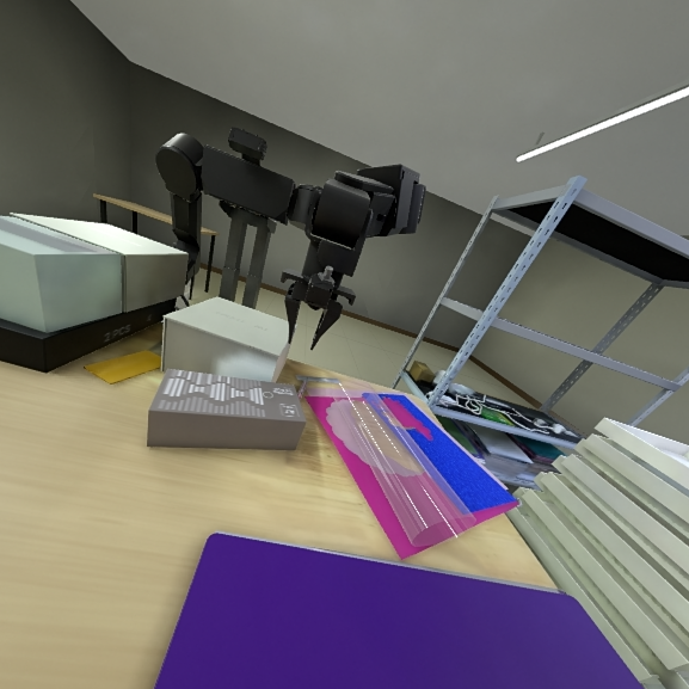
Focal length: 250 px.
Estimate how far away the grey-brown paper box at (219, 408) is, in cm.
30.8
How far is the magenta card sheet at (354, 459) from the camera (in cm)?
38.8
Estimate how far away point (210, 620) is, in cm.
18.3
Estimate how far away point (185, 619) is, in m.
0.179
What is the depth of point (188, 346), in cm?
40.6
